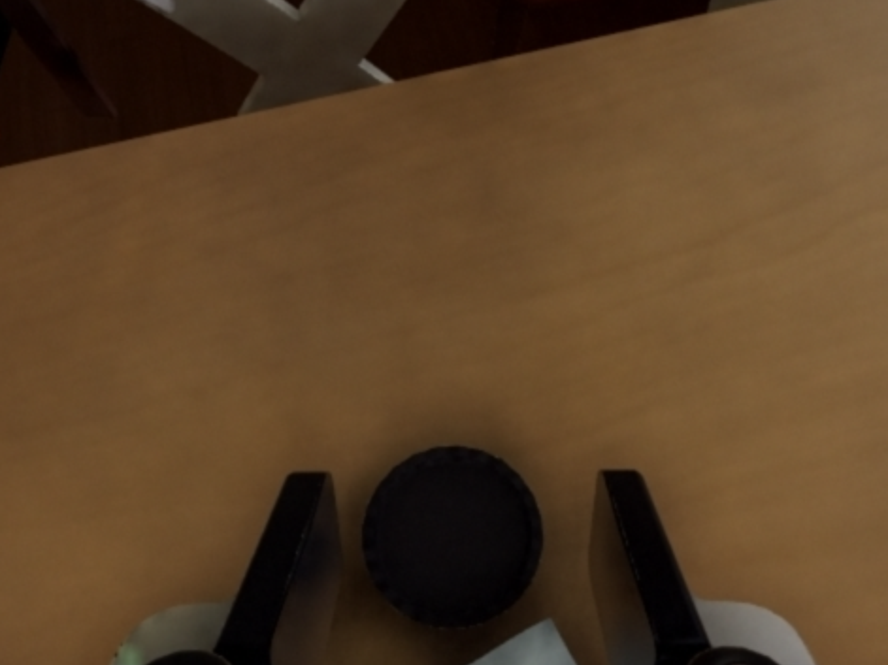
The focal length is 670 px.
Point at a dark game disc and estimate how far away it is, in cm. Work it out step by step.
Position in the image: (438, 558)
Edge pixels: (452, 445), (452, 629)
Apparent size = 629 - 445 = 184 px
True size ≈ 3.3 cm
Distance from the camera = focal length * true size / apparent size = 670 * 3.3 / 184 = 12.0 cm
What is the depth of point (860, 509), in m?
0.13
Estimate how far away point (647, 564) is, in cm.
8.6
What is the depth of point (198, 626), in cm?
8.1
